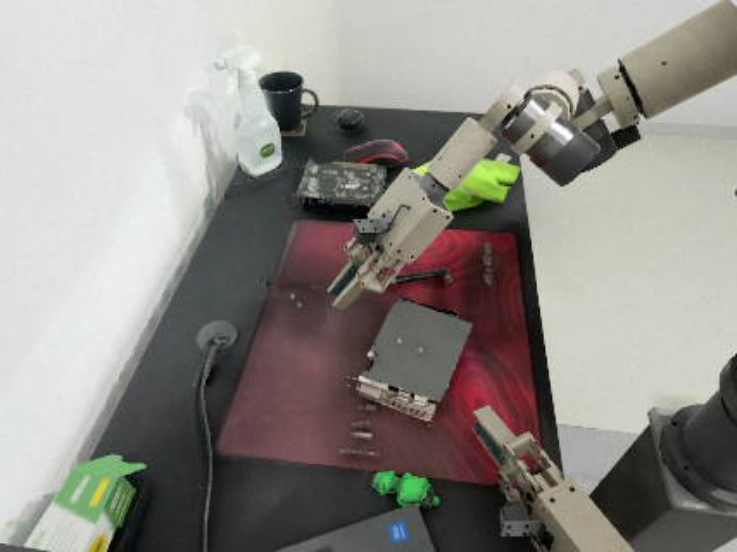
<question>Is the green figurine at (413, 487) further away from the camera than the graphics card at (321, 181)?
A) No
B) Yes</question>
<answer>A</answer>
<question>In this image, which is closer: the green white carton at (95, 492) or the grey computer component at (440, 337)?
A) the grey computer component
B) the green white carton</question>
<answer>B</answer>
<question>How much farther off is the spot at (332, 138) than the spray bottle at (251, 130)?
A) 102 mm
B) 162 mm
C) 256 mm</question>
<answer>B</answer>
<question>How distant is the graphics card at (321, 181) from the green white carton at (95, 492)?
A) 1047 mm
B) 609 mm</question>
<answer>B</answer>
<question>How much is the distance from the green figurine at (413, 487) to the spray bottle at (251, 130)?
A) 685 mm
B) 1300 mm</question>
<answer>A</answer>
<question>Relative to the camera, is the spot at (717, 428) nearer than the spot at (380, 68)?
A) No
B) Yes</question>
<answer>B</answer>
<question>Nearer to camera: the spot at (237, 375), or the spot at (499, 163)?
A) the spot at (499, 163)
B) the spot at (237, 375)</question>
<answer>B</answer>
